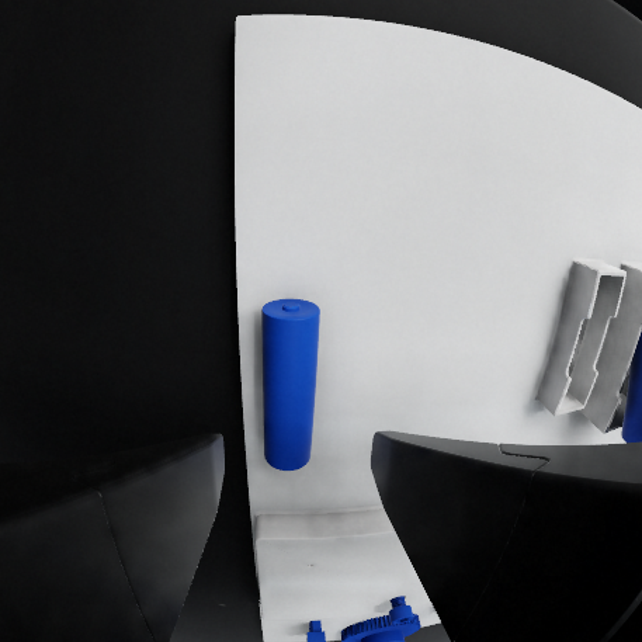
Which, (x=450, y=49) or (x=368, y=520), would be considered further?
(x=368, y=520)

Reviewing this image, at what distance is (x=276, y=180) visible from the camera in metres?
0.081

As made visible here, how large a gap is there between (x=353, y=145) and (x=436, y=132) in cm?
2.3

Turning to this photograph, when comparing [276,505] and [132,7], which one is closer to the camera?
[132,7]

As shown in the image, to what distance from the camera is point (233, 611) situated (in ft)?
0.614

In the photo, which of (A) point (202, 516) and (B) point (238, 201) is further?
(B) point (238, 201)

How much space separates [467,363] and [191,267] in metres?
0.090

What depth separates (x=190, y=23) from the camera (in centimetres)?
6.5

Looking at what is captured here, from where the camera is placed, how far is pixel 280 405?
3.51 inches

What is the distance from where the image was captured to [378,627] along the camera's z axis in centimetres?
18.8

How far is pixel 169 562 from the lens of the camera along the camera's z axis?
42 millimetres

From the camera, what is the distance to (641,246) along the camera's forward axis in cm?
10.2

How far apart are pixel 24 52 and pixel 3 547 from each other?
129 millimetres

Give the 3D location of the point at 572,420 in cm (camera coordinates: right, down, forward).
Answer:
(11.7, 4.8, 13.1)

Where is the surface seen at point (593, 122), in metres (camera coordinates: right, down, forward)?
(0.096, -0.062, 0.082)

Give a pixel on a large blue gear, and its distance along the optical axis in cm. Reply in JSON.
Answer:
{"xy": [380, 630], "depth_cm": 19.0}

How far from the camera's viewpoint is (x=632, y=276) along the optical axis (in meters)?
0.098

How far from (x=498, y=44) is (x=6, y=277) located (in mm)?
180
